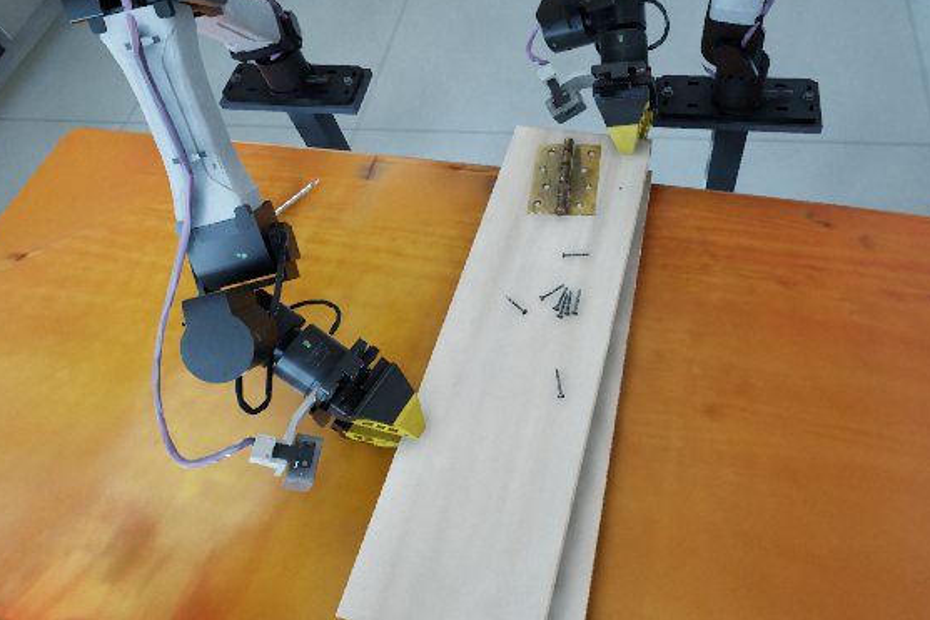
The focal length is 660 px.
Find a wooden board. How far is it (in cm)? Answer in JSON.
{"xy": [438, 570], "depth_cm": 54.9}
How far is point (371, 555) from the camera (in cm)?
56.2
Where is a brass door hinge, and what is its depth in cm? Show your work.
Pixel: (558, 194)
Edge pixels: (532, 174), (599, 180)
Size in pixels = √((599 − 532)² + (180 − 174)²) = 67 px
Real size ≈ 7.8 cm
Depth = focal length × real size ÷ size in pixels = 660 × 7.8 ÷ 67 = 76.8 cm
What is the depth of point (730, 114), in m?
0.835
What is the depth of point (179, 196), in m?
0.564
